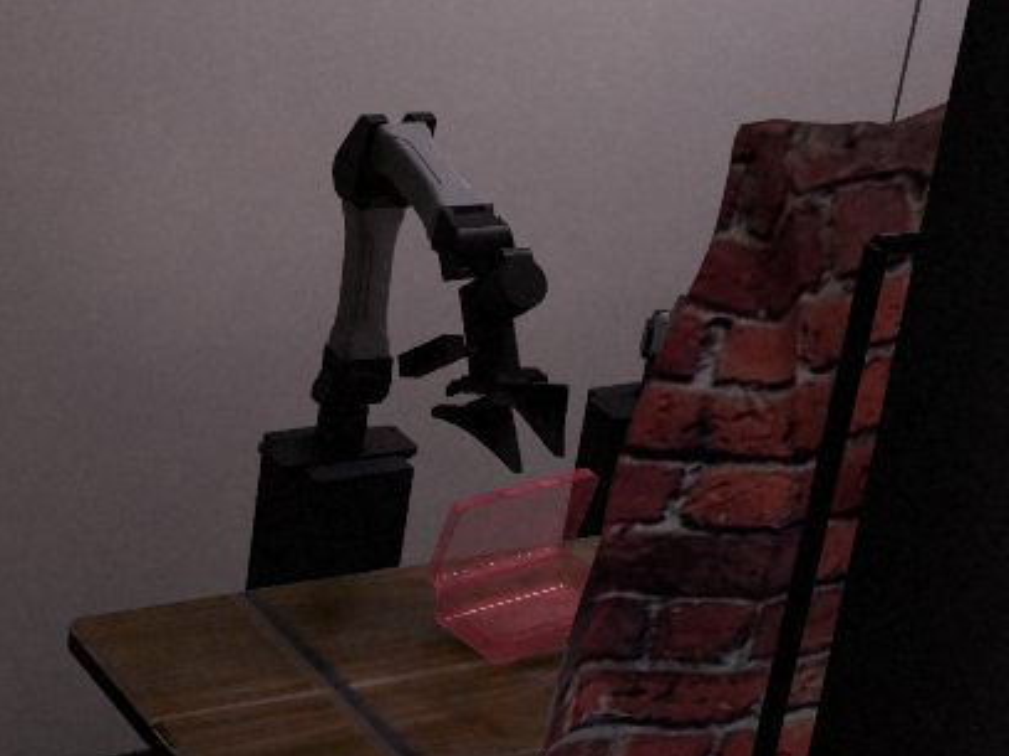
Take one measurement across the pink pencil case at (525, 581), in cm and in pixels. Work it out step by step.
Real span ≈ 18.6 cm
Edges: (502, 488), (542, 651)
Span in the image = √((542 − 502)² + (651 − 488)²) = 168 px
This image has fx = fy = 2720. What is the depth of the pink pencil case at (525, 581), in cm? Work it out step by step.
Depth = focal length × real span ÷ span in the image = 2720 × 18.6 ÷ 168 = 301.1 cm
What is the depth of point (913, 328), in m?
1.651
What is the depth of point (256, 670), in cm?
291.8
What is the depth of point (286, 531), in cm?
342.9
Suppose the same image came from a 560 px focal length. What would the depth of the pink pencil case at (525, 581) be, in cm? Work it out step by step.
Depth = focal length × real span ÷ span in the image = 560 × 18.6 ÷ 168 = 62.0 cm
